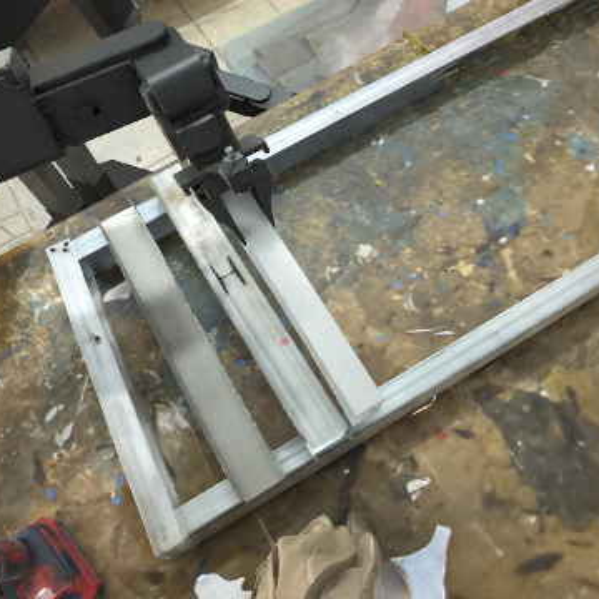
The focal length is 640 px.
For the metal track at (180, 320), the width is 2 inches.
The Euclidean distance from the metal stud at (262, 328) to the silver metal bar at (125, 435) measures 8 inches.
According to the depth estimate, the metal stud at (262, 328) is 31 inches from the camera.
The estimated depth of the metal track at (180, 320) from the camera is 33 inches.
